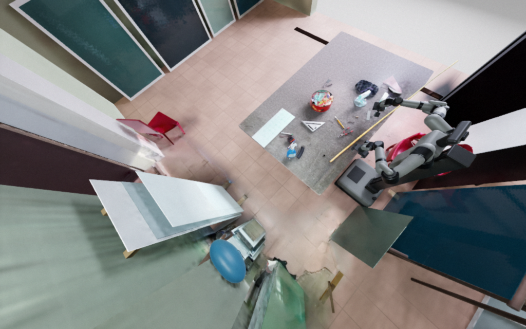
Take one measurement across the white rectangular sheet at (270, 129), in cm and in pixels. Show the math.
Actual size: about 51.3 cm
Opposite edges: (257, 142), (288, 112)
Size in the image = sqrt((288 - 257)^2 + (142 - 112)^2) = 43 px
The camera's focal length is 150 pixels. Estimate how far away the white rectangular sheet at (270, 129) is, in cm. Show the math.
Depth = focal length * actual size / size in the image = 150 * 51.3 / 43 = 179.0 cm
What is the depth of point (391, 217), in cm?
152.6
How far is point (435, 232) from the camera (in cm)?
125.1
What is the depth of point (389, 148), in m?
2.16
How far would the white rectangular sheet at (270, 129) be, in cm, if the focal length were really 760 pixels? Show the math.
Depth = focal length * actual size / size in the image = 760 * 51.3 / 43 = 906.7 cm
